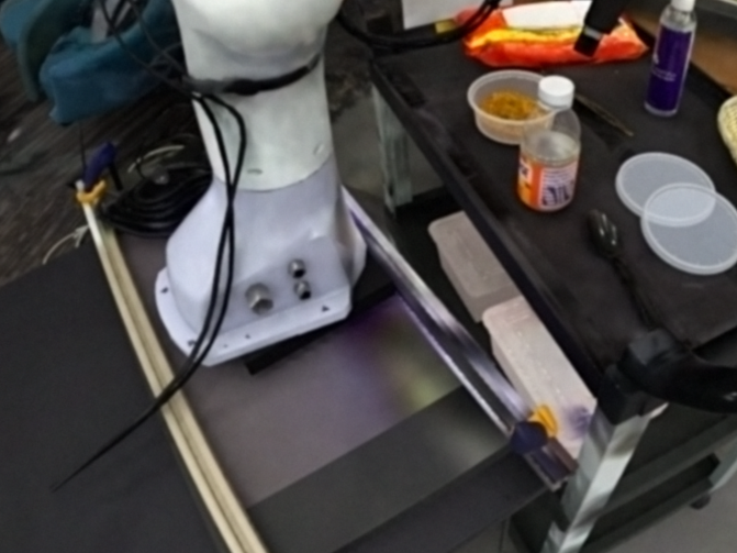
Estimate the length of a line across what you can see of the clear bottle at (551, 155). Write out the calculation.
True size: about 6.0 cm
Edge pixels: (520, 152), (578, 158)
Size in the image = sqrt((578 - 520)^2 + (158 - 152)^2) = 58 px
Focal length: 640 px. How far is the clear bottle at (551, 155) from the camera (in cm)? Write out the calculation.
Distance = focal length * true size / size in the image = 640 * 6.0 / 58 = 66.2 cm
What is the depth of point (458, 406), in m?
0.571
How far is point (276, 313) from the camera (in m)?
0.588
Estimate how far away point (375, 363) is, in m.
0.604
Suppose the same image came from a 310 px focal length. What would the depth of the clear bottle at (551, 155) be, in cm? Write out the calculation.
Distance = focal length * true size / size in the image = 310 * 6.0 / 58 = 32.1 cm
